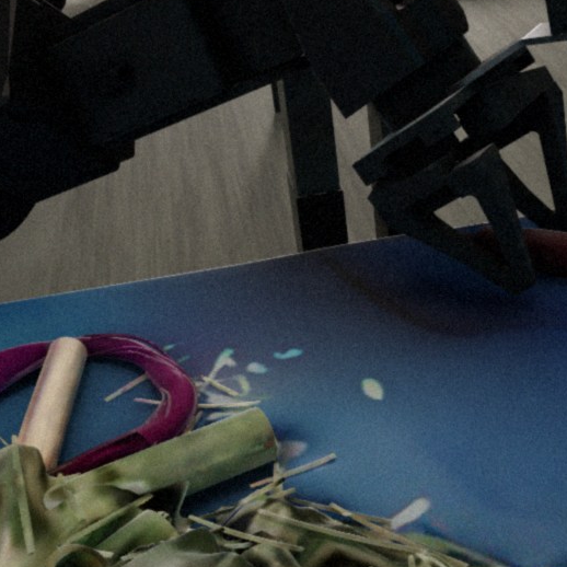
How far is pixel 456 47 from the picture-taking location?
504 millimetres

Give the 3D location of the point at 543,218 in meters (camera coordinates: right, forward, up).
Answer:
(0.142, 0.561, 0.035)

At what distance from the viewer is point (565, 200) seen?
21.62 inches

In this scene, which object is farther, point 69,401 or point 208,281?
point 208,281

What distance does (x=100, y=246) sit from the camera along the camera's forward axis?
93.73 inches

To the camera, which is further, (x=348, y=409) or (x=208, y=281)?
(x=208, y=281)

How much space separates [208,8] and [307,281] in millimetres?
159

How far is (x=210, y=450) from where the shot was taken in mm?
411

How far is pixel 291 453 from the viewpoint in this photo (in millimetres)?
437

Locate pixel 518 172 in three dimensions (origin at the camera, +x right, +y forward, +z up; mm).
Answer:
(557, 2443, 263)

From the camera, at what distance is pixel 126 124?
23.30 inches

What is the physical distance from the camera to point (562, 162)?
541 millimetres

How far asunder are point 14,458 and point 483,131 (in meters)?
0.267

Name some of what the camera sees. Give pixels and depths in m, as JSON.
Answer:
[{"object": "green hollow tube", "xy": [253, 448], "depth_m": 0.416}]

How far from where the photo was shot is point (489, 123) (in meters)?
0.497

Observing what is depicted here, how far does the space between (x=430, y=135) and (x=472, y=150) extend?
0.316ft

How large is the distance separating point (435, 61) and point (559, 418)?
0.181 metres

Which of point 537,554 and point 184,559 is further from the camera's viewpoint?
point 537,554
